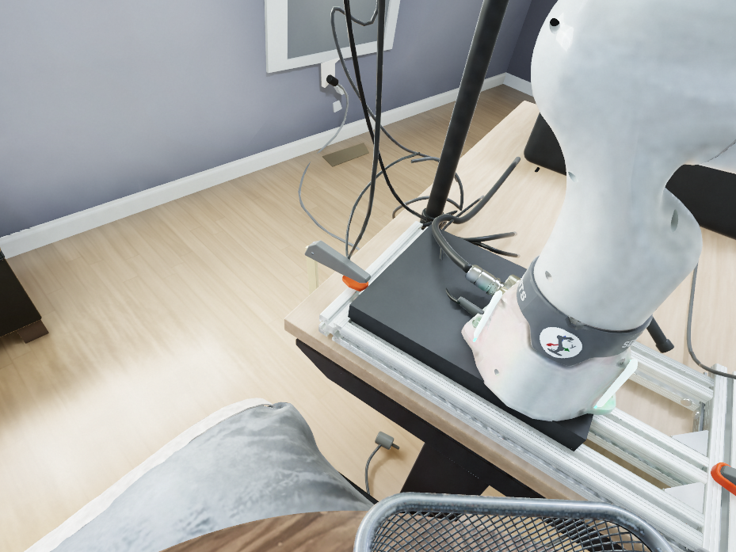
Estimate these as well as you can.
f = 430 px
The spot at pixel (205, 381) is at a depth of 52.1 in.
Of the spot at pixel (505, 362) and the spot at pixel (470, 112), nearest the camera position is the spot at pixel (505, 362).
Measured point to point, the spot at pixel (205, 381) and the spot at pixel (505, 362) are 43.4 in apart.
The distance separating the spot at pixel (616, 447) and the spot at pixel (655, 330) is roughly 8.4 in.
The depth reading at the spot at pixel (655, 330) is 25.0 in.
